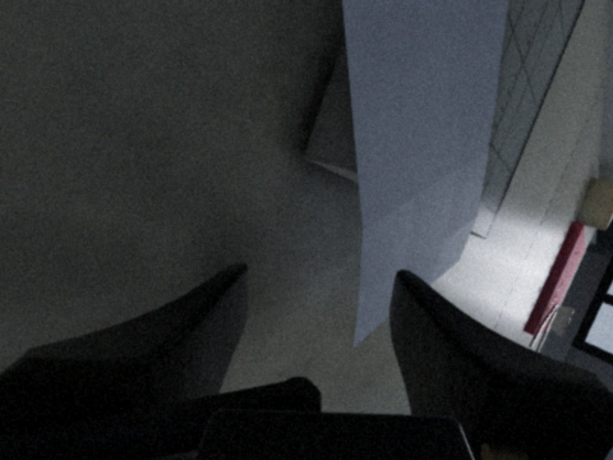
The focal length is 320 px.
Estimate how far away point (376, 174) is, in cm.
11.8
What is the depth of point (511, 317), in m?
0.68
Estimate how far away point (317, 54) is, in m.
0.13
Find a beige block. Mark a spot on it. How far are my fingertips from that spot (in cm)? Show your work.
Where the fingertips would meet: pixel (322, 286), depth ≈ 12.1 cm
Beige block: pixel (599, 207), depth ≈ 84.9 cm
Ahead = object depth − fingertip depth = 84.9 − 12.1 = 72.8 cm
Right of the fingertips ≈ 70.5 cm
Down from the fingertips ≈ -8.1 cm
Distance = √(ahead² + right² + down²) = √(72.8² + 70.5² + (-8.1)²) = 101.7 cm
